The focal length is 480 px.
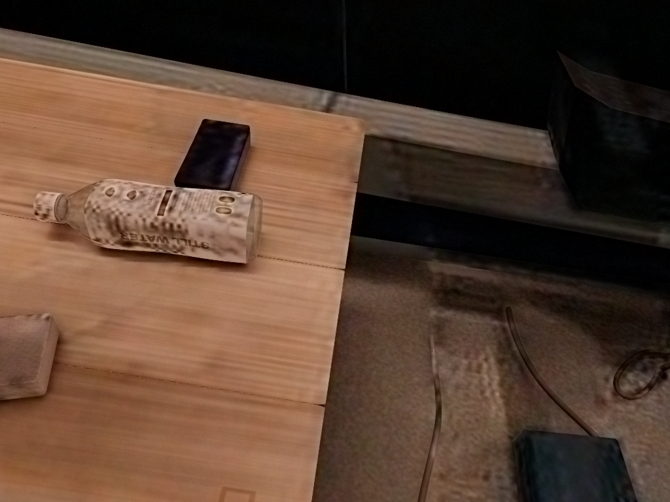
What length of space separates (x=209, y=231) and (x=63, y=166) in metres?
0.236

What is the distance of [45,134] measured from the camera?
593 millimetres

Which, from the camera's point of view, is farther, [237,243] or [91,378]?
[237,243]

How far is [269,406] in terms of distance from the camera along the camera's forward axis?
15.49 inches

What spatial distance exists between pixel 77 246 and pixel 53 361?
0.428 ft

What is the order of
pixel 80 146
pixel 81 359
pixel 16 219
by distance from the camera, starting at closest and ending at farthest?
pixel 81 359 → pixel 16 219 → pixel 80 146

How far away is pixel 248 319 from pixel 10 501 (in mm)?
212

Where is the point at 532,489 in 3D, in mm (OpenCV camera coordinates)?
(313, 378, 766)

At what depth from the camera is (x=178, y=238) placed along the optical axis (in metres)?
0.461

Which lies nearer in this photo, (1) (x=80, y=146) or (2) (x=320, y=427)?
(2) (x=320, y=427)

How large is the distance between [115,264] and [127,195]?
0.069m

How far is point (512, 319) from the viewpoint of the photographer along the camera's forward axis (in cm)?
104.9

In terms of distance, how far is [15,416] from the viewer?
363 mm

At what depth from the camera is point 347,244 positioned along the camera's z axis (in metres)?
0.531

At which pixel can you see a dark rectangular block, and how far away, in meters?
[207,151], 0.562 meters

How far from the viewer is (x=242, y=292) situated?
0.468m

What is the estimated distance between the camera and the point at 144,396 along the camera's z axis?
38.6cm

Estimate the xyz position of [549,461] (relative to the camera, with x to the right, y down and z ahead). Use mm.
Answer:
(355, 349, 801)
